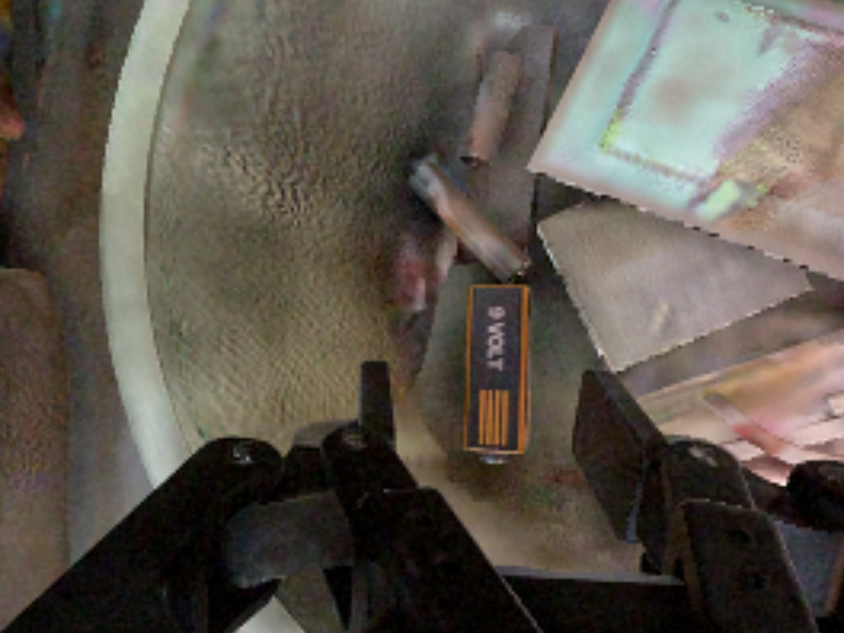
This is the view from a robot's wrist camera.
The pale green packet located at column 768, row 164 sits 93 mm from the gripper's fingertips.
To aim directly at pixel column 222, row 52, the end effector must shift, in its own camera frame, up.
Before approaching pixel column 506, row 340, the arm must first move 11 mm right and 5 mm up.
The remaining forward travel before the fingers are even with pixel column 506, row 340 is 27 mm.
Relative to the end effector, pixel column 222, row 52 falls on the left.
Only counting the approach direction, pixel column 222, row 52 is forward of the fingertip plane by 19 mm.
